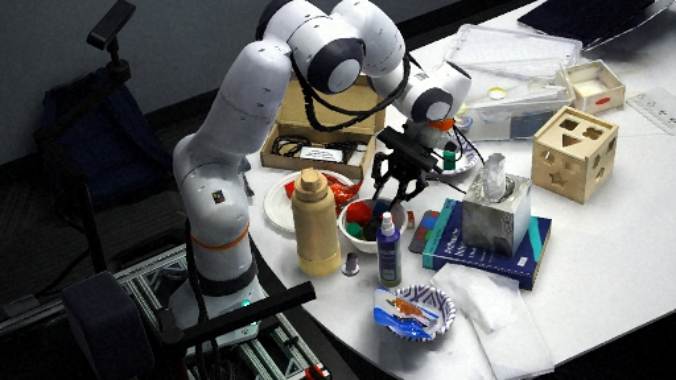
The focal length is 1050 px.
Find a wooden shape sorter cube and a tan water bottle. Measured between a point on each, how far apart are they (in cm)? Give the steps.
Wooden shape sorter cube: pixel (584, 155), depth ≈ 233.2 cm
Tan water bottle: pixel (320, 222), depth ≈ 218.6 cm
Difference across the image ≈ 60.1 cm
Depth difference = 233.2 - 218.6 = 14.6 cm
Distance = √(difference across the image² + depth difference²) = √(60.1² + 14.6²) = 61.8 cm
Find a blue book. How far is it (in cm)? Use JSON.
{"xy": [446, 240], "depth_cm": 228.3}
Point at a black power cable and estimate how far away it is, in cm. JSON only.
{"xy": [285, 141], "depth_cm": 264.7}
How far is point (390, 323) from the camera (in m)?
2.036
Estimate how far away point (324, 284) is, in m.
2.272
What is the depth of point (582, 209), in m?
2.393
